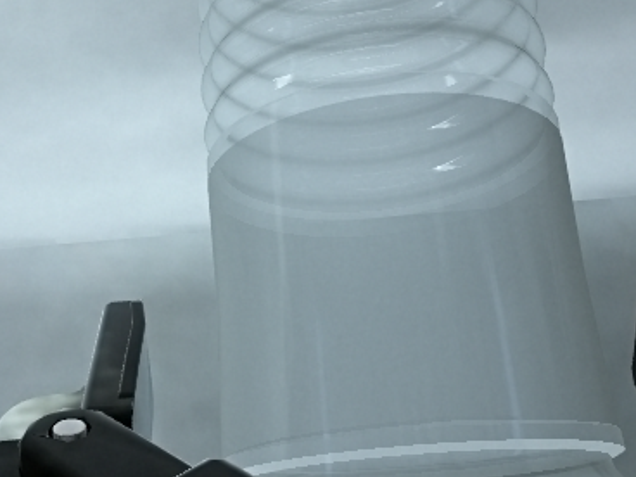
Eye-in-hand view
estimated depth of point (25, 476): 11.0 cm
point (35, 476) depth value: 10.8 cm
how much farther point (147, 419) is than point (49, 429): 3.4 cm
